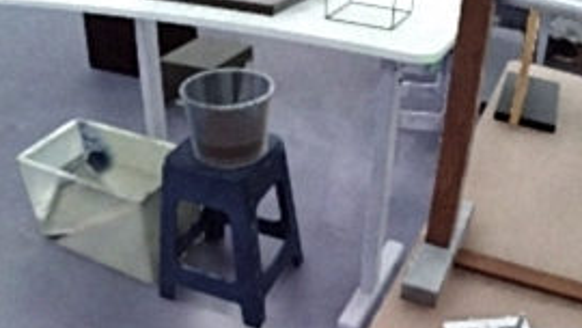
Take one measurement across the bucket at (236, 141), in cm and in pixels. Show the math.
Physical size ≈ 19.7 cm
Edges: (187, 118), (268, 118)
Apparent size = 268 - 187 = 81 px
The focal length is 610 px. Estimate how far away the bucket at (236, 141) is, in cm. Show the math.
Depth = focal length · physical size / apparent size = 610 · 19.7 / 81 = 148.4 cm
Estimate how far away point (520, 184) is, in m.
0.69
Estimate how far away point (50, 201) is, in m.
1.80
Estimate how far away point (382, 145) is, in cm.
146.2
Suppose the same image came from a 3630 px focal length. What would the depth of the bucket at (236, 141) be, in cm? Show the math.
Depth = focal length · physical size / apparent size = 3630 · 19.7 / 81 = 882.9 cm
